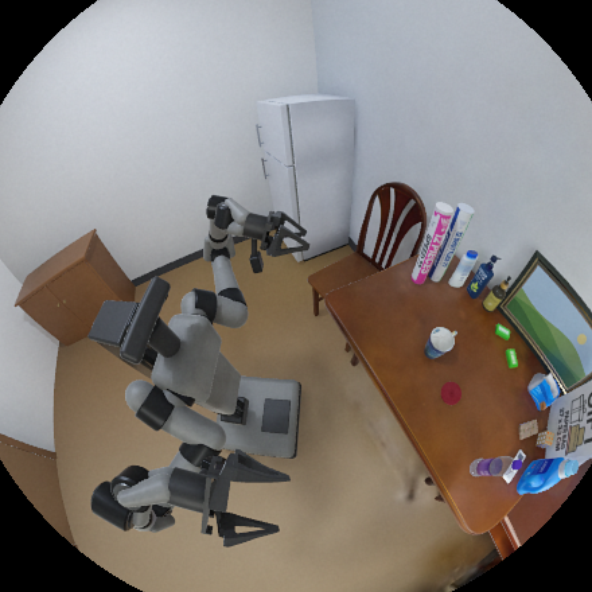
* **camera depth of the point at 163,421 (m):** 0.40
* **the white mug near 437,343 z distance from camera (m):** 0.76
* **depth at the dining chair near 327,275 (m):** 1.49
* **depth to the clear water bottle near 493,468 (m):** 0.37
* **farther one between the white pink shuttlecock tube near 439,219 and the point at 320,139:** point at 320,139
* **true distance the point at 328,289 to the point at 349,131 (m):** 1.12
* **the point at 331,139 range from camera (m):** 1.36
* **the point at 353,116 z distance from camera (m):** 1.27
